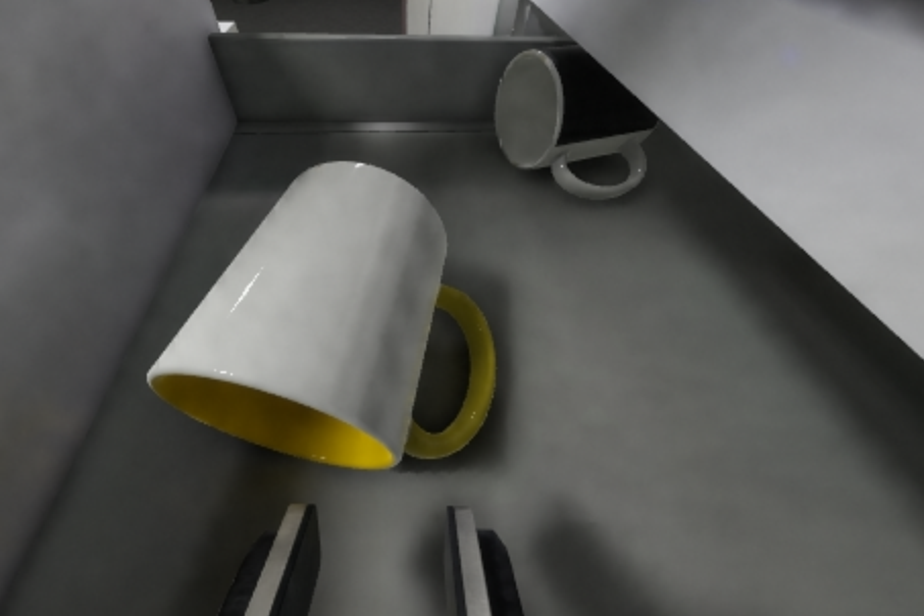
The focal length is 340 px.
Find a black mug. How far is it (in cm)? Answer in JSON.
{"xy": [570, 94], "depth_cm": 21.9}
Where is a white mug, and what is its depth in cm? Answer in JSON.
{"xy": [343, 388], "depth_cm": 8.6}
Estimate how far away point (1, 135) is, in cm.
11.9
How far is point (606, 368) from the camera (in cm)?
17.2
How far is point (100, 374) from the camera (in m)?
0.15
